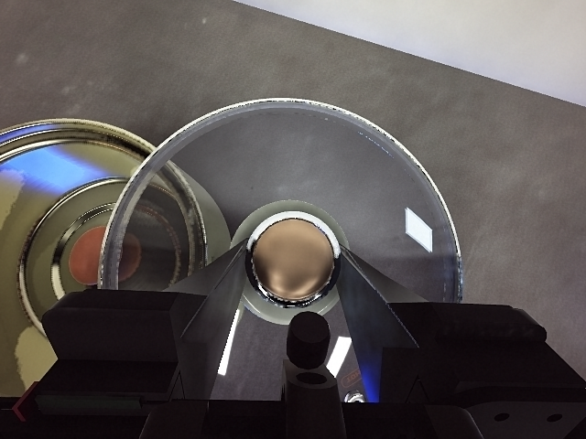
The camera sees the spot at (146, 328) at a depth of 0.060 m.
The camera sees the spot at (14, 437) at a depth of 0.058 m.
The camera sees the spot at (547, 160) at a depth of 0.404 m.
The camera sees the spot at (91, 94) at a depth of 0.373 m.
